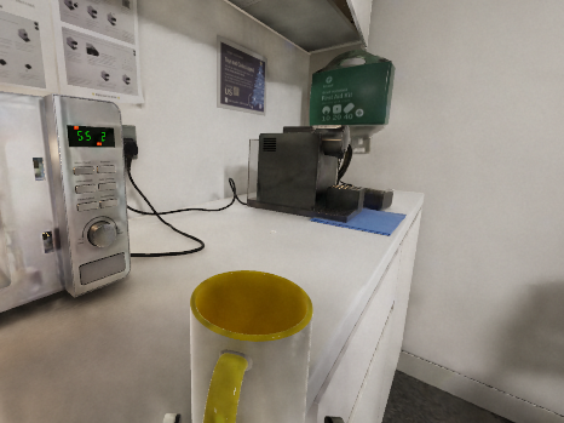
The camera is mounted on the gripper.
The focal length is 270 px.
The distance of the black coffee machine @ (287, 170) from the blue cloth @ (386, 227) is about 290 mm.
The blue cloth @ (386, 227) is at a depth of 740 mm.
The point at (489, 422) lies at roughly 1364 mm from the camera.
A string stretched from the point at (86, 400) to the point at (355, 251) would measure 477 mm.
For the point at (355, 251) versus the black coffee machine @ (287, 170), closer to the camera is the point at (355, 251).
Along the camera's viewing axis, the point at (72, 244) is 273 mm out.
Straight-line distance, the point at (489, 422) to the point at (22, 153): 1807 mm.
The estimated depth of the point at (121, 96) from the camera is 571 mm.
